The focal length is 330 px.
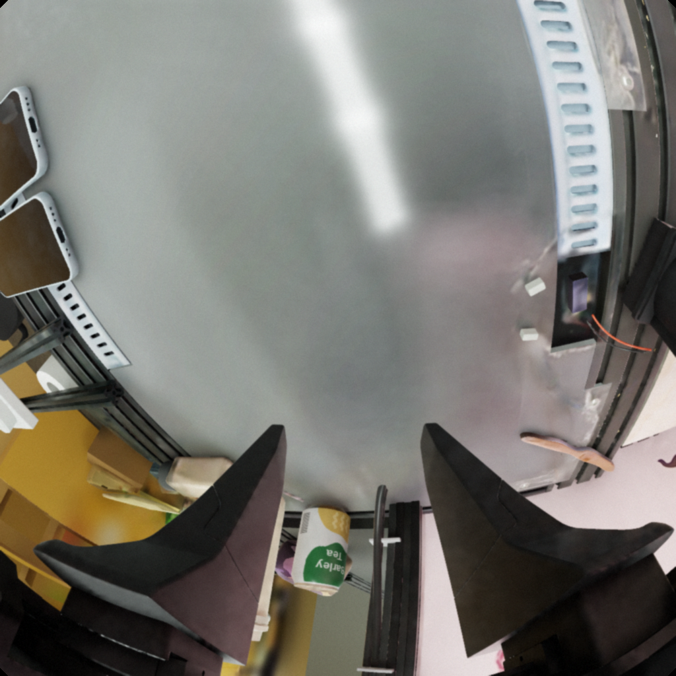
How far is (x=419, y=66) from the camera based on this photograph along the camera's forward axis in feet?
0.344

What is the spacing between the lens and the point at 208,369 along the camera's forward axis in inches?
9.55

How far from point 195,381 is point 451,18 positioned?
29.7 cm

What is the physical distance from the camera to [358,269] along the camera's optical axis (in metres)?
0.176

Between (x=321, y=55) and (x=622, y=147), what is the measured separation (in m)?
0.160

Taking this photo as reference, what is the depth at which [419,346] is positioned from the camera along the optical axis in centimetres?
20.5

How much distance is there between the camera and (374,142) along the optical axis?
0.131m

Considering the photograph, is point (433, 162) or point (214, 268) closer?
point (433, 162)

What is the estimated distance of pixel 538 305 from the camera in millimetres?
174

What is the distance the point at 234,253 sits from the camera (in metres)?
0.176

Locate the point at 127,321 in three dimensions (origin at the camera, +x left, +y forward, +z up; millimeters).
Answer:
(166, 220, 13)

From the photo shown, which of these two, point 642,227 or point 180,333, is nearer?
point 642,227

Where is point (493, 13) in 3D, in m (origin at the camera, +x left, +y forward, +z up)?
(-0.069, 0.080, 0.144)

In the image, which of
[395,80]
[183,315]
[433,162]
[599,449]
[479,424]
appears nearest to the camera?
[395,80]

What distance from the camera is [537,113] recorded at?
0.107 metres

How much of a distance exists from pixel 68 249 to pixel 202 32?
0.176 m

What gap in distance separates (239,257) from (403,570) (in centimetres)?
35.6
